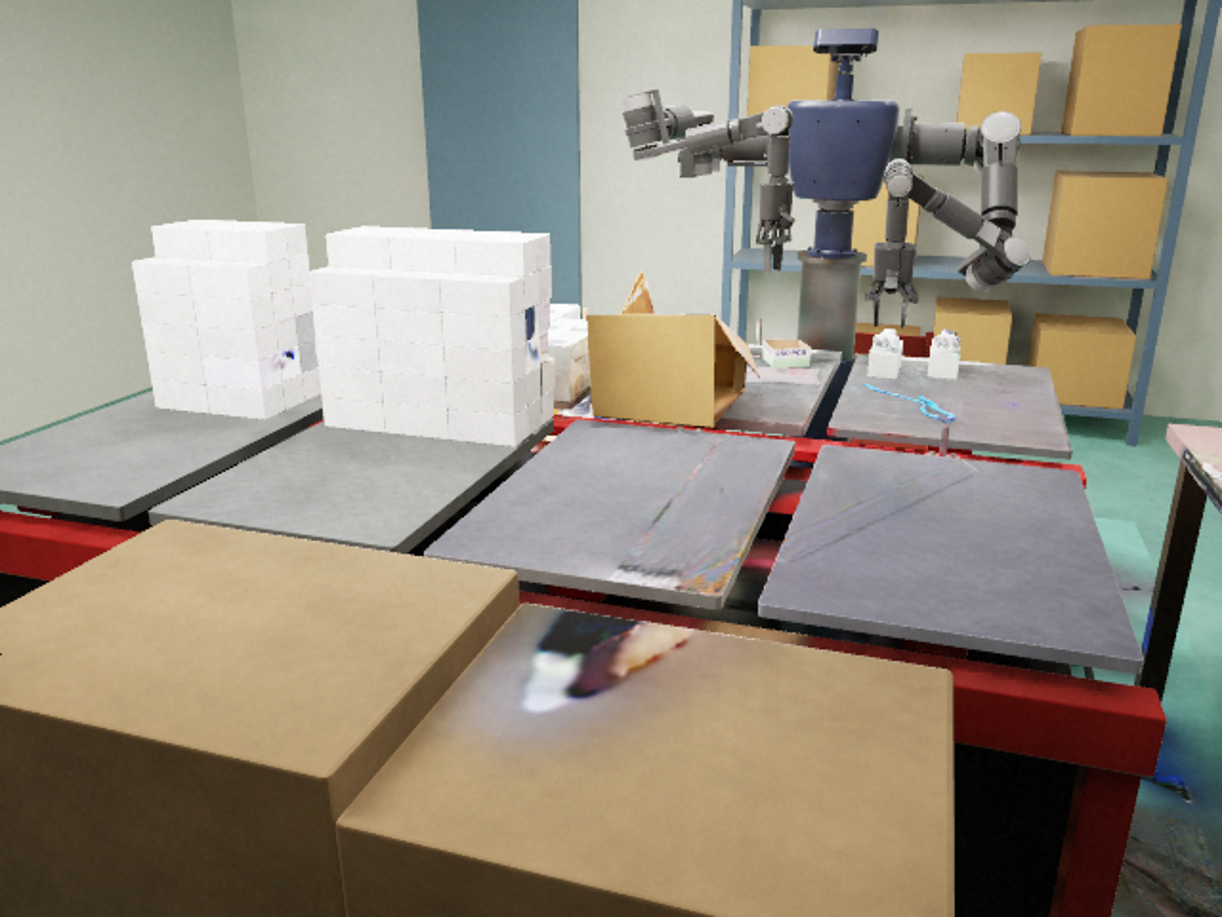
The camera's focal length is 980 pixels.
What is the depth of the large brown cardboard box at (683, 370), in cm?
211.8
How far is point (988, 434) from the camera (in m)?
1.92
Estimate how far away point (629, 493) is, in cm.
163.3
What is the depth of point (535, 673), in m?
1.14
